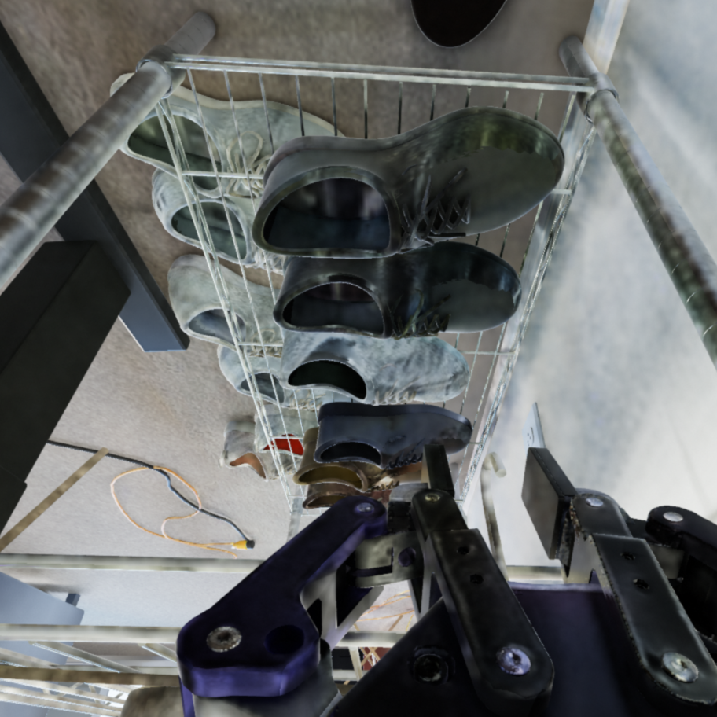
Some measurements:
Guess how far the dark shoe at pixel (343, 217) is from the lens. In inches, please. A rough figure will do. Digits only.
Answer:
19
Range to the point at (27, 307)? In inches, please. A rough figure will do. Digits only.
Answer:
24
Farther one, the point at (27, 494) or the point at (69, 232)?
Answer:
point at (27, 494)
Judge whether the point at (541, 465) lies more than 2.5 inches away from the camera.
Answer:
Yep
Could you figure out which of the point at (708, 103) and the point at (96, 87) is farther away?
Answer:
point at (96, 87)
how far is the point at (96, 87) from the dark shoe at pixel (343, 217) in real life
In inches, please. A rough figure will do. Digits only.
Answer:
14
Guess how far the point at (563, 237) is from the lens. In inches, please. A rough figure will do. Digits only.
Answer:
22
